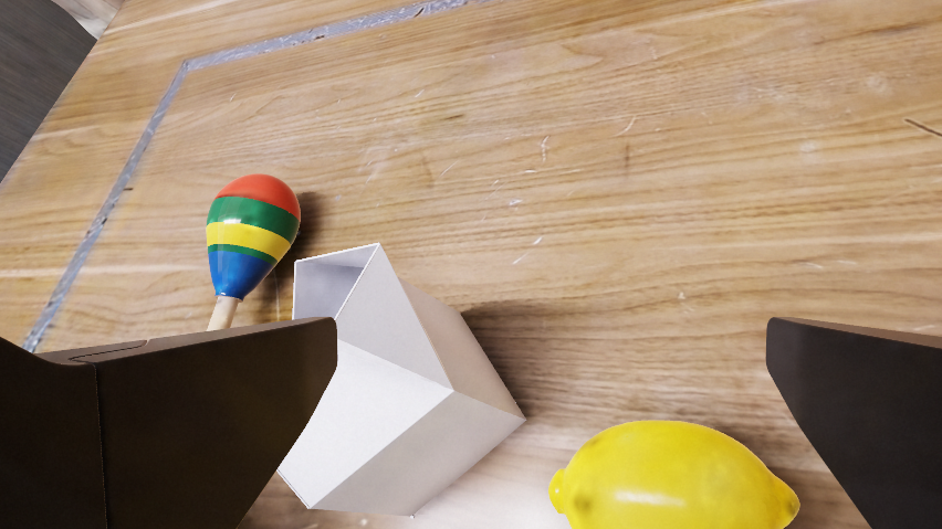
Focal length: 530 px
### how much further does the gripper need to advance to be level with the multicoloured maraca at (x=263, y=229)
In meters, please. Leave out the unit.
0.249

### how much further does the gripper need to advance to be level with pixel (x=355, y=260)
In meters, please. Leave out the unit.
0.115

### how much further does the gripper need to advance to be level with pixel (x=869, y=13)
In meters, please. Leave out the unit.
0.233

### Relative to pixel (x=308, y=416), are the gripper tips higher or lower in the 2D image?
higher

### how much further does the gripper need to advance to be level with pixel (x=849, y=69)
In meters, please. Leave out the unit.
0.217

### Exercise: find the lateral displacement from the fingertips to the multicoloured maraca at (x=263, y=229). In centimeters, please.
left: 19.1

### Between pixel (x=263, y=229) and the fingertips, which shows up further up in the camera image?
pixel (x=263, y=229)

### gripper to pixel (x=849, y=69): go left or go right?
right

